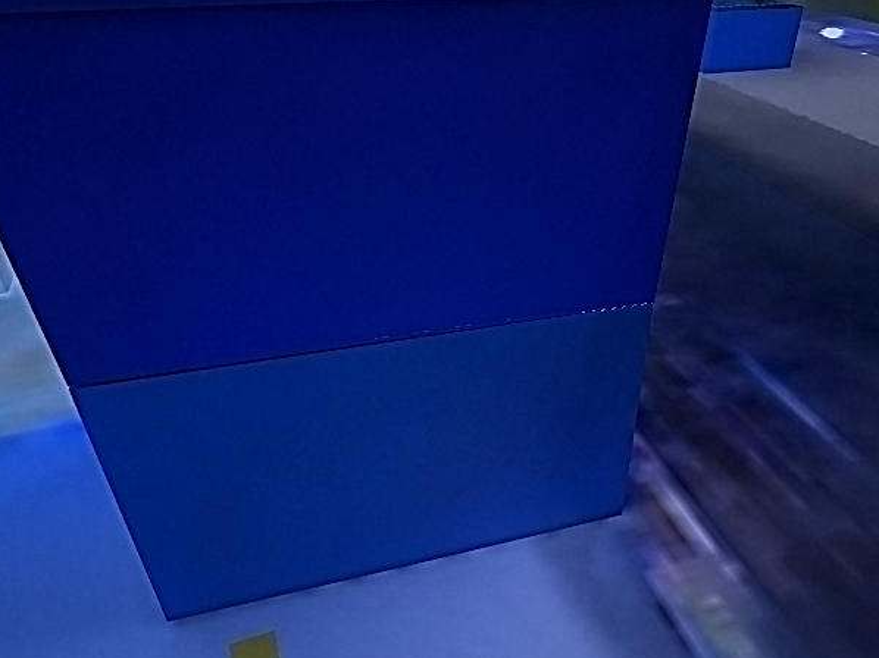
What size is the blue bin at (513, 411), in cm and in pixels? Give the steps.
Actual span ~ 66.7 cm
Opposite edges: (117, 503), (634, 429)
Span in pixels = sqrt((634 - 117)**2 + (503 - 429)**2) = 522 px
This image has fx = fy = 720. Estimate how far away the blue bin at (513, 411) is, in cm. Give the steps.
Distance = focal length * actual span / span in pixels = 720 * 66.7 / 522 = 92.0 cm
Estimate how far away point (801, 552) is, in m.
1.073
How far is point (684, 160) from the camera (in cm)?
250.5
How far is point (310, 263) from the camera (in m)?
0.740
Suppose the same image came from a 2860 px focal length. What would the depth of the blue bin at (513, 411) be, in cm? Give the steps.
Distance = focal length * actual span / span in pixels = 2860 * 66.7 / 522 = 365.4 cm
